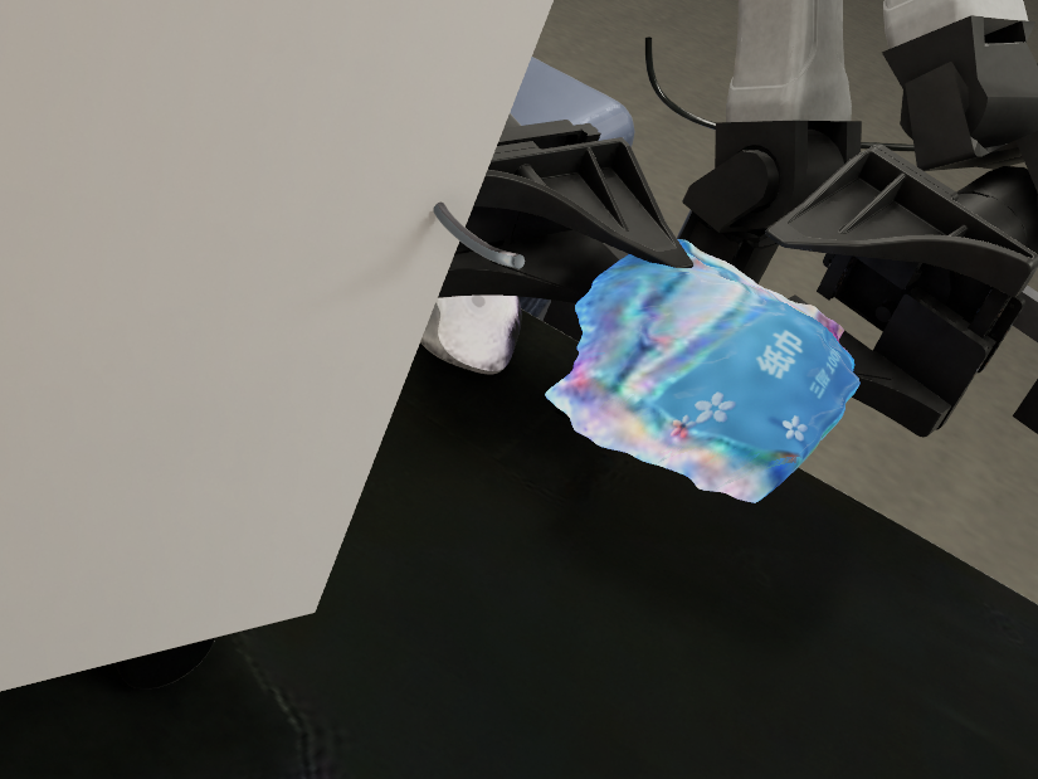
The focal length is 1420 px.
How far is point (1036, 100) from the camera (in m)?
0.786
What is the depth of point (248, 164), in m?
0.388
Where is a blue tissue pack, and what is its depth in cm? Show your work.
Position in the image: (722, 341)
Endpoints: (575, 308), (824, 436)
Size in pixels = √((824 − 575)² + (436 − 308)²) = 280 px
Actual size ≈ 13.0 cm
Depth = focal length × actual size ÷ size in pixels = 1420 × 13.0 ÷ 280 = 65.9 cm
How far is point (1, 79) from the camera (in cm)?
33.1
